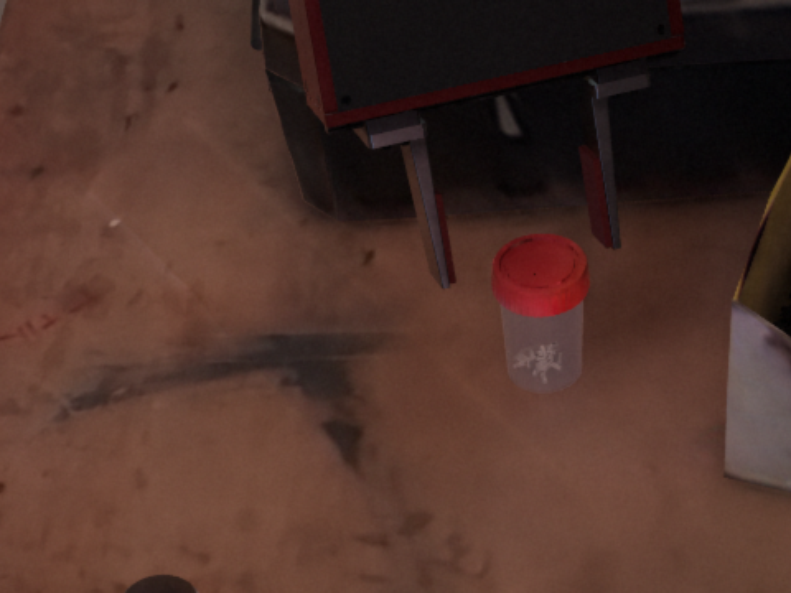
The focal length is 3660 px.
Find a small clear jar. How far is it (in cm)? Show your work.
Location: (559, 341)
Endpoints: (506, 350), (581, 345)
Apparent size = sqrt((581 - 506)^2 + (350 - 345)^2) = 75 px
Actual size ≈ 3.4 cm
Depth = focal length * actual size / apparent size = 3660 * 3.4 / 75 = 165.9 cm
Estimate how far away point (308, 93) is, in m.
1.571
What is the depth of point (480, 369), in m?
1.673
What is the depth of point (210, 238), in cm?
175.9
